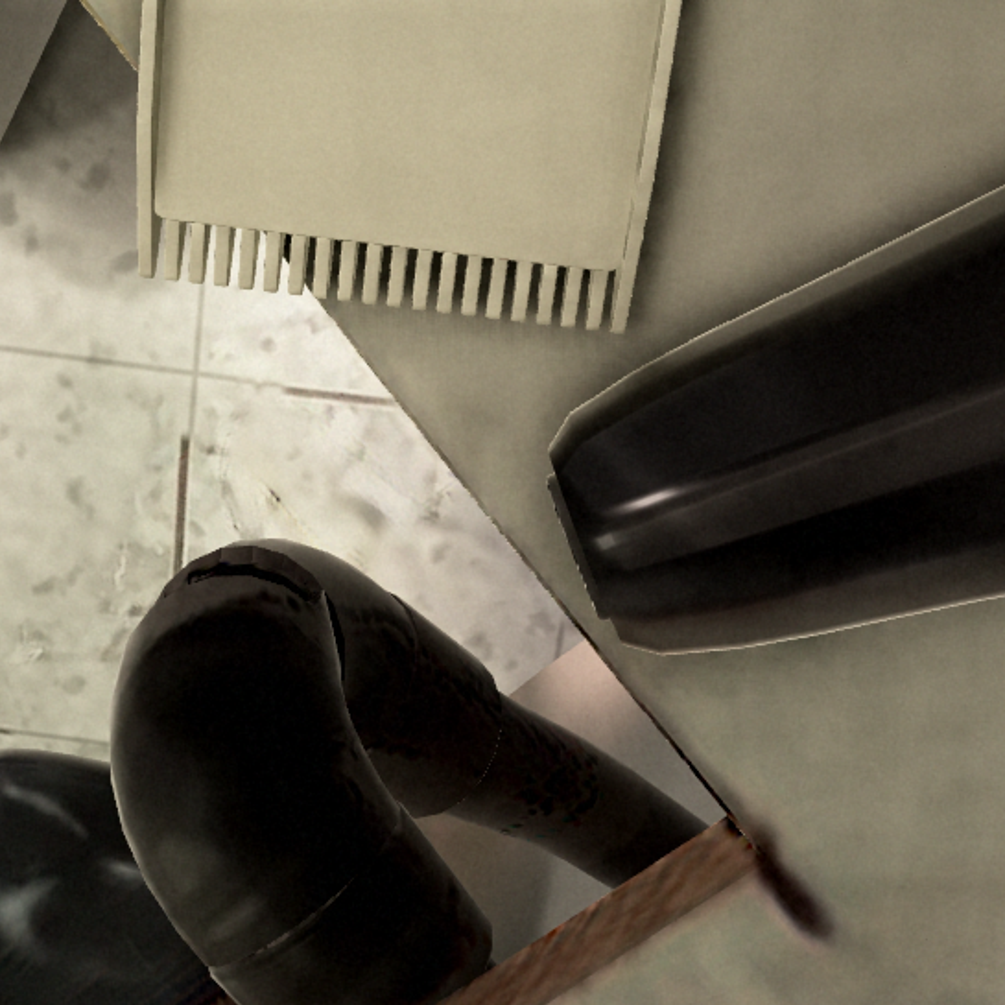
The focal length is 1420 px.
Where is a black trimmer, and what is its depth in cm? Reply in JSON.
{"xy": [815, 500], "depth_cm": 11.8}
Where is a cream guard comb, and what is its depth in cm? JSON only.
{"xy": [524, 85], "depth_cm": 13.1}
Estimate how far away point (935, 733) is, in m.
0.155
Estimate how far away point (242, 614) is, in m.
0.200
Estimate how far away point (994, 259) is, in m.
0.117
